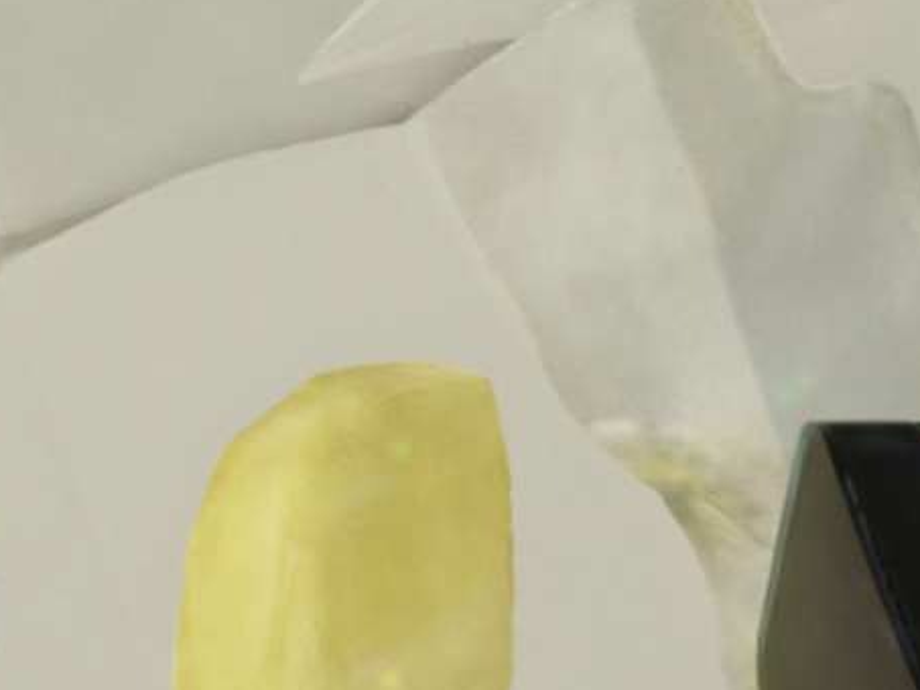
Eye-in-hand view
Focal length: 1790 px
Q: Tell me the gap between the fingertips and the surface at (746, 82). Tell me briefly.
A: The surface at (746, 82) is 90 mm away.
